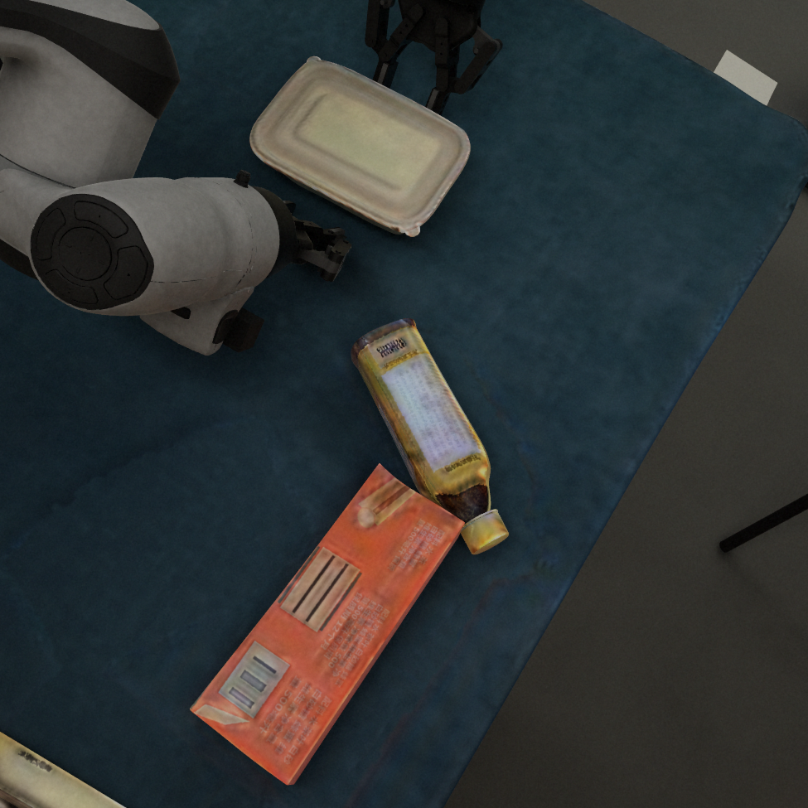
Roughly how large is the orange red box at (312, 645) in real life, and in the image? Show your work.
Real span ≈ 22.6 cm
Opposite edges: (239, 749), (421, 494)
Span in pixels = √((421 − 239)² + (749 − 494)²) = 313 px
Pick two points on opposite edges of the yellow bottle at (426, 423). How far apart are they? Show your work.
Real span ≈ 6.3 cm
Opposite edges: (393, 440), (460, 406)
Span in pixels = √((460 − 393)² + (440 − 406)²) = 75 px
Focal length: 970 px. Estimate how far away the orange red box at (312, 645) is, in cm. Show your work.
Distance = focal length × real span / span in pixels = 970 × 22.6 / 313 = 70.0 cm
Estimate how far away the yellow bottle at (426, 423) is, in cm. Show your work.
Distance = focal length × real span / span in pixels = 970 × 6.3 / 75 = 81.5 cm
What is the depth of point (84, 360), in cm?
85.0
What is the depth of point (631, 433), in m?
0.87
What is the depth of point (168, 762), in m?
0.73
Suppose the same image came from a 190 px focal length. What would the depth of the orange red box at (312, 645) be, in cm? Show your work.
Distance = focal length × real span / span in pixels = 190 × 22.6 / 313 = 13.7 cm
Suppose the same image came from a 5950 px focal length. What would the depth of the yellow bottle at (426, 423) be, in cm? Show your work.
Distance = focal length × real span / span in pixels = 5950 × 6.3 / 75 = 499.8 cm
